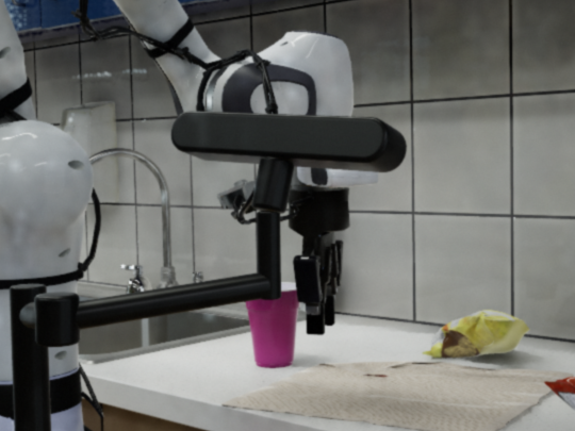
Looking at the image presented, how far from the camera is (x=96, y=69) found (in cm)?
239.8

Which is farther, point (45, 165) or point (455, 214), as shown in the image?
point (455, 214)

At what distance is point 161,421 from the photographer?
4.478 feet

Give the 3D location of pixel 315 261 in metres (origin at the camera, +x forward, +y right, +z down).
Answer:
(1.112, 0.032, 0.052)

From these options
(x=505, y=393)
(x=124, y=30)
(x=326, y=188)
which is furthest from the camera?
(x=505, y=393)

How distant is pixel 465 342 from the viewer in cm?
144.8

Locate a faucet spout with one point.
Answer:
(166,250)

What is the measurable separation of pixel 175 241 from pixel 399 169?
659 millimetres

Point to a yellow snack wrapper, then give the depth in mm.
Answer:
(469, 332), 1431 mm

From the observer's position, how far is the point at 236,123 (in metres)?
0.672

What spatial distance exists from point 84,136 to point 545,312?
1.195 m

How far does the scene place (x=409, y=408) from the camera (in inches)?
46.52

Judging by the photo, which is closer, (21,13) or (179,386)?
(179,386)

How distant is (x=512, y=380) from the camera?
51.61 inches

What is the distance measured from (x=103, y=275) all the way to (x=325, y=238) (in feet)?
4.500

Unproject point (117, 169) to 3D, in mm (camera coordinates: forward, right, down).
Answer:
(2361, -411, -111)

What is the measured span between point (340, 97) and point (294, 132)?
488 millimetres

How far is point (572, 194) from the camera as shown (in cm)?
156.1

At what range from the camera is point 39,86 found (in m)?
2.569

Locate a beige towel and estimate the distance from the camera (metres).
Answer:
(368, 388), 1.285 metres
